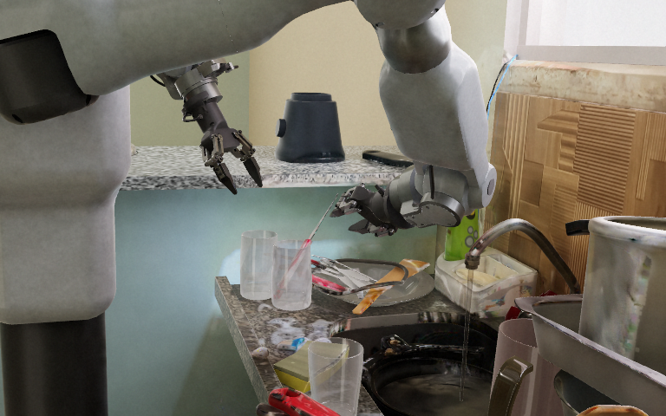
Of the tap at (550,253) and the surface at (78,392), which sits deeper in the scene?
the tap at (550,253)

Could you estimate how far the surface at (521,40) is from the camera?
145.7 cm

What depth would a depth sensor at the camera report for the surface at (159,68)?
70.5 cm

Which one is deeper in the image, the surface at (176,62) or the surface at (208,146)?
the surface at (208,146)

